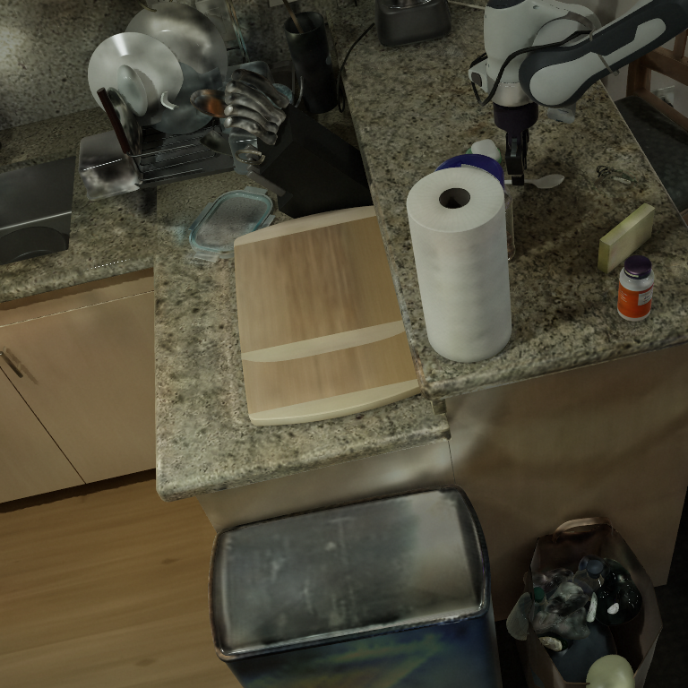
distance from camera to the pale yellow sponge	1.50 metres
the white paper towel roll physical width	0.13 metres
